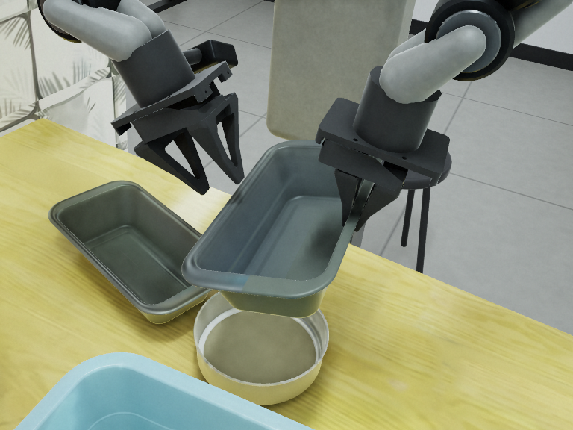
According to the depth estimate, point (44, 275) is 0.724 metres from the camera.
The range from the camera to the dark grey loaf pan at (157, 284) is 0.724 metres.
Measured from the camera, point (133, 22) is 0.461 metres away.
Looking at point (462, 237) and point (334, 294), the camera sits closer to point (334, 294).
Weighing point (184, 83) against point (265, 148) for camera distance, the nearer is point (184, 83).
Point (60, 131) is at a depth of 1.006 metres.
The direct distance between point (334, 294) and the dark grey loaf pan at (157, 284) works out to 0.227 metres.
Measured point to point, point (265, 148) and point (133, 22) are 2.009 metres apart.
